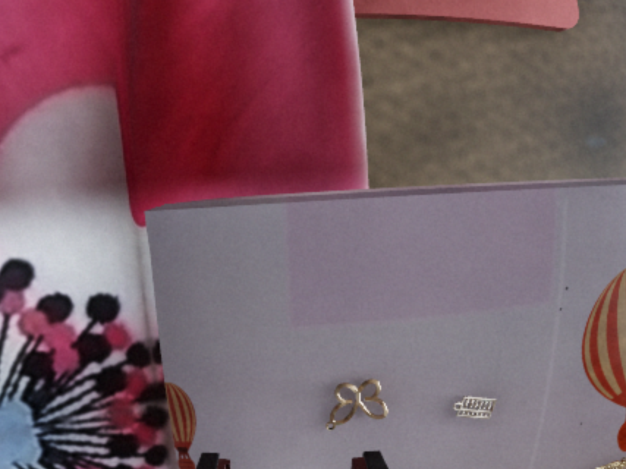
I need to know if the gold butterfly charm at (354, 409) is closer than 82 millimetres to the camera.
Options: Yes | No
No
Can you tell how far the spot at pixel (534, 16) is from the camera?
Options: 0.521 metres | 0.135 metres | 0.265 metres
0.521 metres
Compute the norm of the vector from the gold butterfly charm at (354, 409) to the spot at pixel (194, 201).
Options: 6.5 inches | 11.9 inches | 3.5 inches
3.5 inches
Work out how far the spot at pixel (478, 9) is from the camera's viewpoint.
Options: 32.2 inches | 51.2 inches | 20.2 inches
20.2 inches
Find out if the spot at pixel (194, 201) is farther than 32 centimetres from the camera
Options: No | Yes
No
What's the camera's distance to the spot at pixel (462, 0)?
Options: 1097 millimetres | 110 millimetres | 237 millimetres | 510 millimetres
510 millimetres
